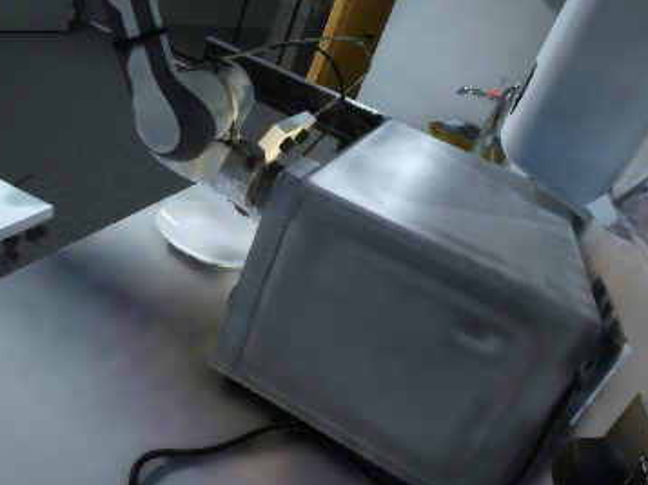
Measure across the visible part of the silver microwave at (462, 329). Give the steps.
Actual size ≈ 29.8 cm
Opposite edges: (257, 228), (575, 386)
Size in the image = √((575 − 257)² + (386 − 228)²) = 355 px
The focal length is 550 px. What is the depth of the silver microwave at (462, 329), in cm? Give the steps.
Distance = focal length × actual size / size in the image = 550 × 29.8 / 355 = 46.2 cm
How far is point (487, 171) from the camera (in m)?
0.765
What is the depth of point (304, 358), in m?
0.537
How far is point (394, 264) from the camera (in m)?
0.479
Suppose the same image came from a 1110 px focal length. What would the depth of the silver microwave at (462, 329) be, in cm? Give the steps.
Distance = focal length × actual size / size in the image = 1110 × 29.8 / 355 = 93.2 cm
